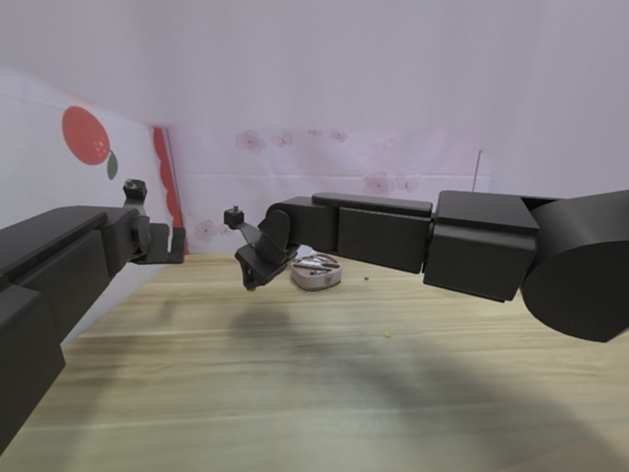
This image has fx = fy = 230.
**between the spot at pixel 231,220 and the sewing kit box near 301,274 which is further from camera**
sewing kit box near 301,274

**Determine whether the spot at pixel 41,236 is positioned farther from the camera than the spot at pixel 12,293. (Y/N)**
Y

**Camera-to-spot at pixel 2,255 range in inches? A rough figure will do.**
6

